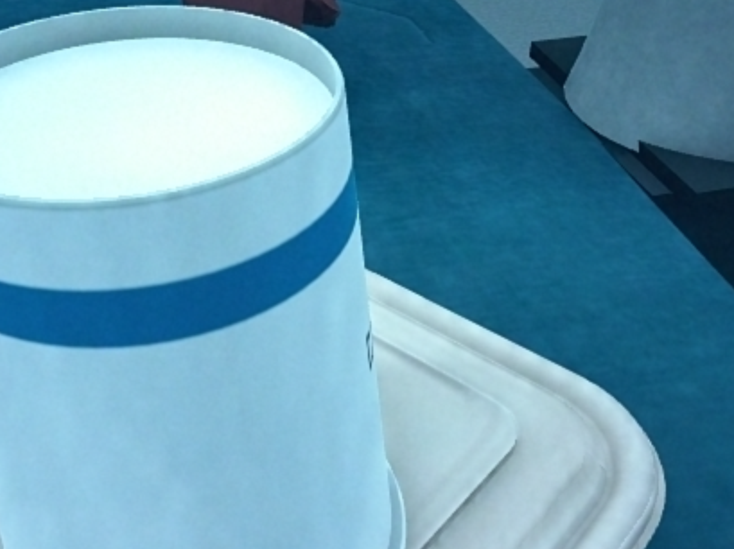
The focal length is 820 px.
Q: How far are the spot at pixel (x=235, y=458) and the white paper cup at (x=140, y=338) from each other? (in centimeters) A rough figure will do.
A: 2 centimeters.
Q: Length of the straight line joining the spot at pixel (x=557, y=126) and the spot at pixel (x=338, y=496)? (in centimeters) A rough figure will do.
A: 34 centimeters.
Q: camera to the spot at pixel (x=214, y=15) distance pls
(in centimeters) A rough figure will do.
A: 12 centimeters.
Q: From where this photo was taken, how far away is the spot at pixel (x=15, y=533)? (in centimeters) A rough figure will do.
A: 11 centimeters.
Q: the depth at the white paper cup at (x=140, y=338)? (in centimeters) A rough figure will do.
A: 8 centimeters.
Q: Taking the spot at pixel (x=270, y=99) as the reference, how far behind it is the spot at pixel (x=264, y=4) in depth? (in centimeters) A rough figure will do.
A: 30 centimeters.
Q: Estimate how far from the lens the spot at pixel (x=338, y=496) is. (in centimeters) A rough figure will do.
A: 11 centimeters.
